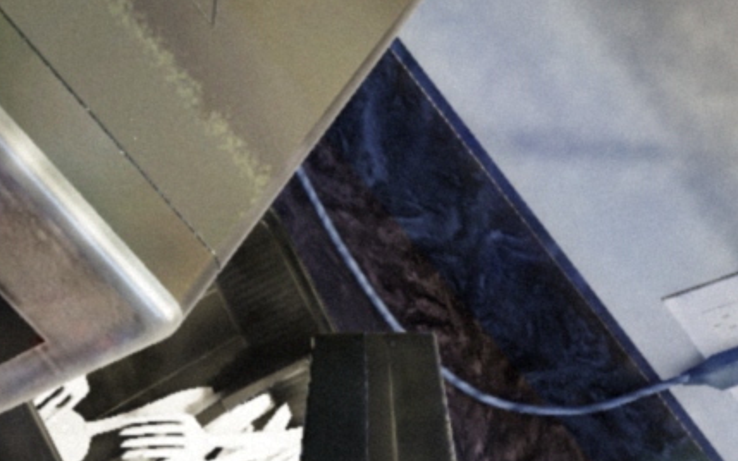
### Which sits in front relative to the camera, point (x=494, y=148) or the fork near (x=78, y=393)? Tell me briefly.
It's the fork near (x=78, y=393).

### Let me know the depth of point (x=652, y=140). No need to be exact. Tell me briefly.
Around 32 inches.

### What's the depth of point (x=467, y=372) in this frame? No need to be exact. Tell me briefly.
The camera is 37 inches from point (x=467, y=372).

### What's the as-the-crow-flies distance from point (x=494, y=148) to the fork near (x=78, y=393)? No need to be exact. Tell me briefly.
Looks like 16 inches.

